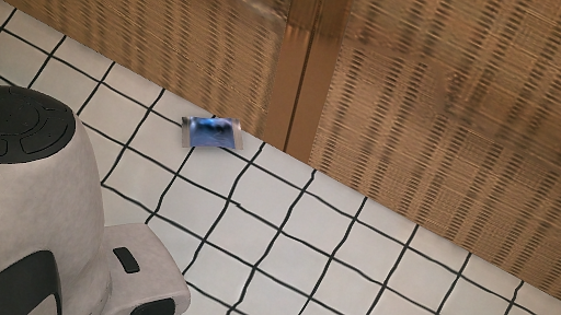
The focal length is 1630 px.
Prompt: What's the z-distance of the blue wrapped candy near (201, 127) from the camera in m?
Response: 1.32 meters

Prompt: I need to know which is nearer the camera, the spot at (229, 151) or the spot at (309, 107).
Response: the spot at (229, 151)

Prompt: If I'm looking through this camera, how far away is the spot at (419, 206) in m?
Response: 1.89 meters

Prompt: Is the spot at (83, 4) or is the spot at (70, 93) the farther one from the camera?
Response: the spot at (83, 4)

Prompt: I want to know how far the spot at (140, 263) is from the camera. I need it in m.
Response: 0.96 meters

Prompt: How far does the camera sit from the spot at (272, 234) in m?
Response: 1.30 meters

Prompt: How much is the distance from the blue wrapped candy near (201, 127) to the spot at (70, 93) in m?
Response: 0.11 meters

